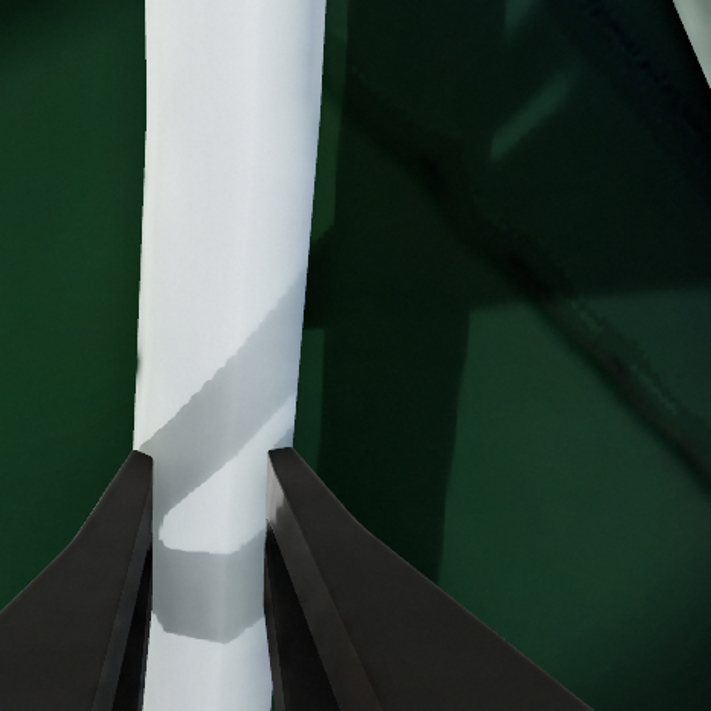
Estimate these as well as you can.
- Estimate the camera's range to the spot at pixel [679, 499].
- The spot at pixel [679, 499] is at a depth of 17.2 centimeters.
- Let me know the depth of the spot at pixel [499, 330].
- From the lens, the spot at pixel [499, 330] is about 15.1 centimeters away.
- The spot at pixel [54, 478] is how far from the camera?
- In camera coordinates, the spot at pixel [54, 478] has a depth of 13.5 centimeters.
- From the camera, how far is the spot at pixel [493, 63]?
- The distance from the camera to the spot at pixel [493, 63] comes out to 13.7 centimeters.
- Can you tell how much farther the camera is from the spot at pixel [696, 438] than from the spot at pixel [369, 342]?
- Relative to the camera, the spot at pixel [696, 438] is deeper than the spot at pixel [369, 342] by 2.4 centimeters.
